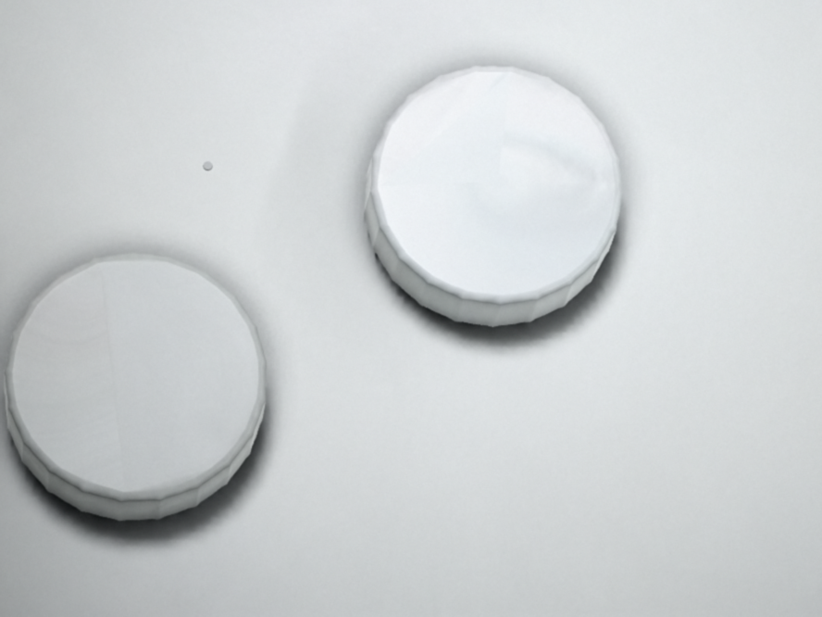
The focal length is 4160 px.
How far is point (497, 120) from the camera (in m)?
0.649
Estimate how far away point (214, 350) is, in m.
0.630
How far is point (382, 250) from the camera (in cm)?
64.7
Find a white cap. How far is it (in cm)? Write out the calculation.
Location: (523, 178)
Edge pixels: (455, 321), (530, 72)
Size in the image = √((530 - 455)² + (321 - 72)²) = 260 px
Real size ≈ 4.1 cm
Distance = focal length × real size / size in the image = 4160 × 4.1 / 260 = 65.6 cm
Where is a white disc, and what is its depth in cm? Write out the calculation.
Location: (132, 391)
Edge pixels: (135, 251), (135, 519)
Size in the image = 519 - 251 = 268 px
Real size ≈ 4.1 cm
Distance = focal length × real size / size in the image = 4160 × 4.1 / 268 = 63.6 cm
